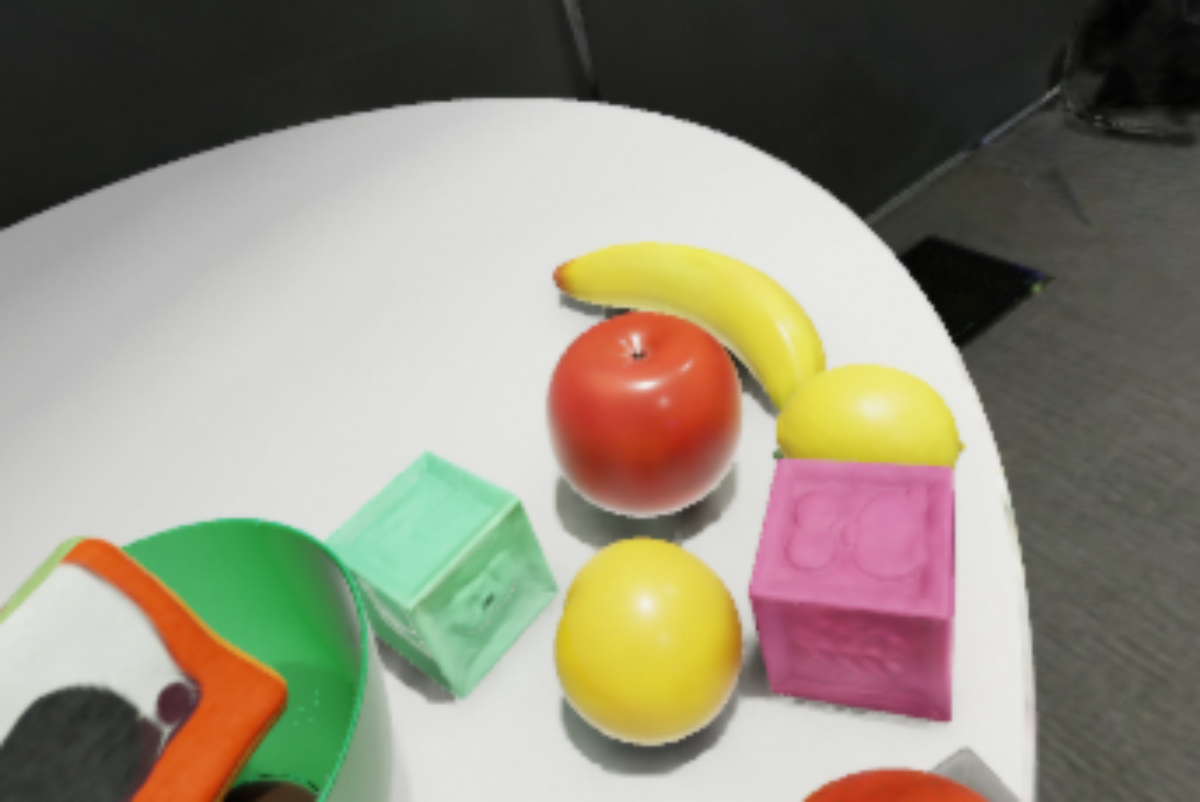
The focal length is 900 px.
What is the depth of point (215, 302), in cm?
62.0
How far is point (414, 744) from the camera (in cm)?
31.0
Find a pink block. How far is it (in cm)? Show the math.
Position in the image: (827, 530)
Endpoints: (847, 706), (859, 462)
Size in pixels = √((859 − 847)² + (706 − 462)²) = 244 px
Actual size ≈ 7.4 cm
Distance from the camera = focal length × actual size ÷ size in pixels = 900 × 7.4 ÷ 244 = 27.3 cm
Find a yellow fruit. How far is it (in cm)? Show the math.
Position in the image: (627, 632)
Endpoints: (618, 738), (682, 546)
Size in pixels = √((682 − 618)² + (738 − 546)²) = 202 px
Actual size ≈ 5.9 cm
Distance from the camera = focal length × actual size ÷ size in pixels = 900 × 5.9 ÷ 202 = 26.3 cm
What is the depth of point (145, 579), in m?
0.246
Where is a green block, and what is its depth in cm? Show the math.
Position in the image: (463, 572)
Endpoints: (376, 494), (519, 637)
Size in pixels = √((519 − 376)² + (637 − 494)²) = 202 px
Actual size ≈ 7.4 cm
Distance from the camera = focal length × actual size ÷ size in pixels = 900 × 7.4 ÷ 202 = 33.0 cm
